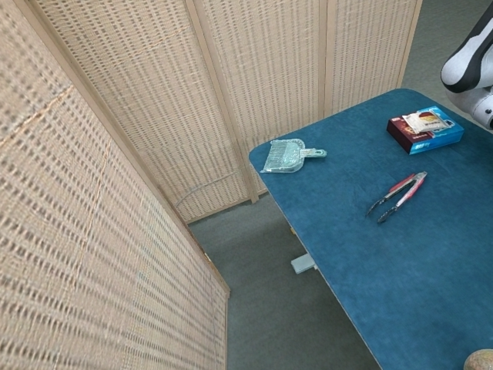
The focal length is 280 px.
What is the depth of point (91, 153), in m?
0.533
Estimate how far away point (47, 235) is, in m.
0.404
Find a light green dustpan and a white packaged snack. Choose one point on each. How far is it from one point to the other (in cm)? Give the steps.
Light green dustpan: at (283, 159), depth ≈ 93.7 cm
White packaged snack: at (418, 126), depth ≈ 86.3 cm
Offset across the image ≈ 42.1 cm
Depth offset = 93.7 − 86.3 = 7.4 cm
Straight-line distance = √(offset across the image² + depth offset²) = √(42.1² + 7.4²) = 42.7 cm
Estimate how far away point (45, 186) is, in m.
0.415
